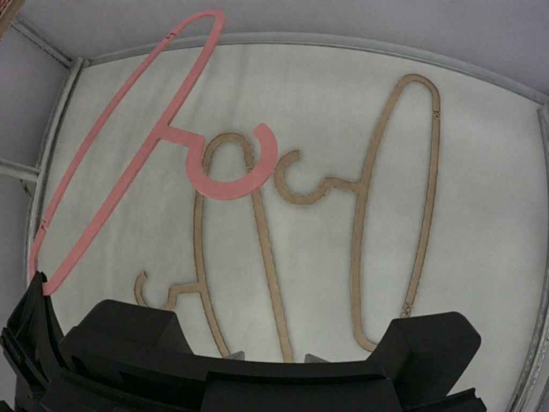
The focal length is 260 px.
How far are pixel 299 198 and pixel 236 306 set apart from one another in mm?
171

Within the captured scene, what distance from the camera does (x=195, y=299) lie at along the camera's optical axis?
349 millimetres

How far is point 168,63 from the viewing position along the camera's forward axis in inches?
16.49

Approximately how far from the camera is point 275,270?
0.34 metres

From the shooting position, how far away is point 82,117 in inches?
17.17

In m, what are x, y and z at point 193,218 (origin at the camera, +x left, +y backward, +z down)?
(0.115, -0.361, 0.018)

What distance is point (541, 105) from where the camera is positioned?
1.009 ft

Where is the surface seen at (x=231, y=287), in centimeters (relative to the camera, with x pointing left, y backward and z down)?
(5.8, -34.5, 11.1)

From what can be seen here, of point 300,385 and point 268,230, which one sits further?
point 268,230

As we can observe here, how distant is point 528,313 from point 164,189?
2.121ft

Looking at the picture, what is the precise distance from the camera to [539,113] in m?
0.30

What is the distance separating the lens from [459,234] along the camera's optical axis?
311 mm

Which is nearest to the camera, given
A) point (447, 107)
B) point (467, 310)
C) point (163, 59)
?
point (467, 310)

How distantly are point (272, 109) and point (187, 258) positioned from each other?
0.25 metres

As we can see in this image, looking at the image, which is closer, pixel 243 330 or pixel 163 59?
pixel 243 330

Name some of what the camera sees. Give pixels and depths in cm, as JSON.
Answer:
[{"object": "pink hanger", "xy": [223, 190], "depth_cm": 19.8}, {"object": "beige hanger", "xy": [203, 286], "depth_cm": 34.8}]

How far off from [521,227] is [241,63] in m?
0.55

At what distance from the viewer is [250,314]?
0.34m
